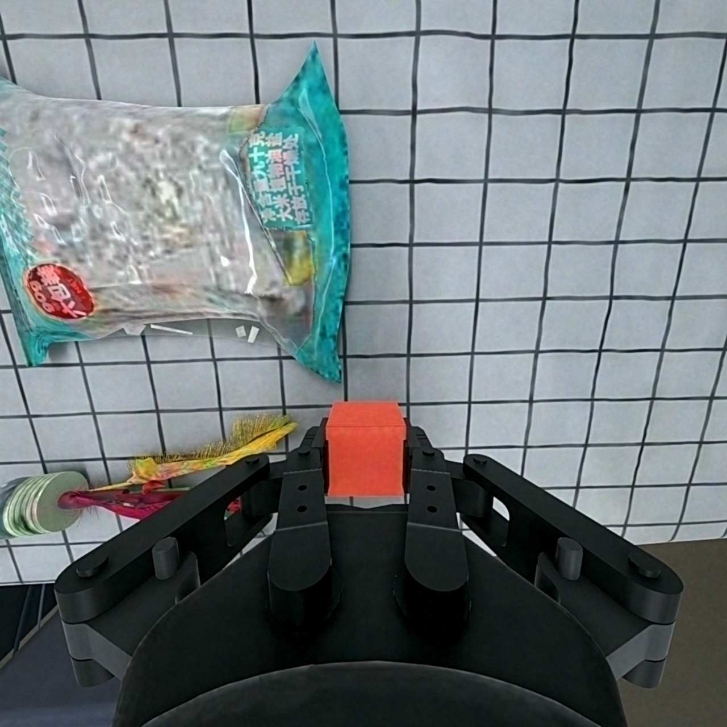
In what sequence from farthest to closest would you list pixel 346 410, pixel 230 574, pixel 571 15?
pixel 571 15 → pixel 346 410 → pixel 230 574

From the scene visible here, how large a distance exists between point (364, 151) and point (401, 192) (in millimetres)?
33

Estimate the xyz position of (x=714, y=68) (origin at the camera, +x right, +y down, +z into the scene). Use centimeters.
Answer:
(21.4, -18.0, 17.1)

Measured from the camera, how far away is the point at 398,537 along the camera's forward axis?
71 mm

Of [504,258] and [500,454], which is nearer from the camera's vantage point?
[504,258]

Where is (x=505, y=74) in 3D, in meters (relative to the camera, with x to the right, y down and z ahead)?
(0.086, -0.175, 0.169)

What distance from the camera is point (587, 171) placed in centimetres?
18.2

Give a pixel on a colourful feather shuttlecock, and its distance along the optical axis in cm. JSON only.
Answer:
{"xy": [43, 495], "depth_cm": 18.7}

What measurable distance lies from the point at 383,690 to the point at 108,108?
24.0cm

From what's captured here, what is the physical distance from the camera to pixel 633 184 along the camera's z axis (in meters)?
0.18

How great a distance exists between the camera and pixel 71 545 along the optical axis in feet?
0.77

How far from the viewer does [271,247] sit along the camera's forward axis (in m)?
0.16

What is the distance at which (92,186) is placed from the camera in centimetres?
14.3

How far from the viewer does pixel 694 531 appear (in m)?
0.24

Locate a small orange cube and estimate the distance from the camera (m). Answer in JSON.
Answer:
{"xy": [378, 471], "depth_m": 0.128}

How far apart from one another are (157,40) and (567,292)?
299 millimetres

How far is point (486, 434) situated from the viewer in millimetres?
220

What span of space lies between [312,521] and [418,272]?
0.17 meters
